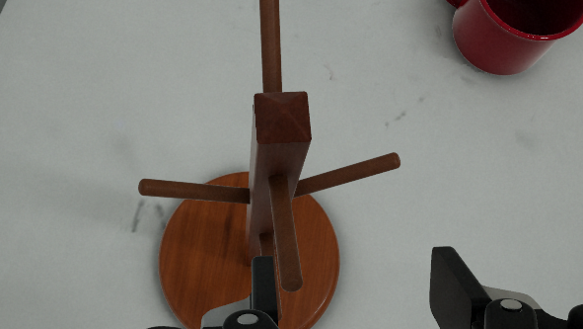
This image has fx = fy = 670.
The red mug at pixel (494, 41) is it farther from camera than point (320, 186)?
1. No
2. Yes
2. Yes
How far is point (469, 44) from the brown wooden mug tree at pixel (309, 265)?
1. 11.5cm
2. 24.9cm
2. 24.9cm
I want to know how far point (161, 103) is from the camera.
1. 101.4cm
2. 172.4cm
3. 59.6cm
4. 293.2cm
3. 59.6cm
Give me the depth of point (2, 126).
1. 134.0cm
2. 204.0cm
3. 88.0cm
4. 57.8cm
4. 57.8cm
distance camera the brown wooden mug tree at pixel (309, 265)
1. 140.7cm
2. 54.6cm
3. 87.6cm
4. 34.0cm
2. 54.6cm
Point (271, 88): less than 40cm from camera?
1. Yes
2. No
1. Yes
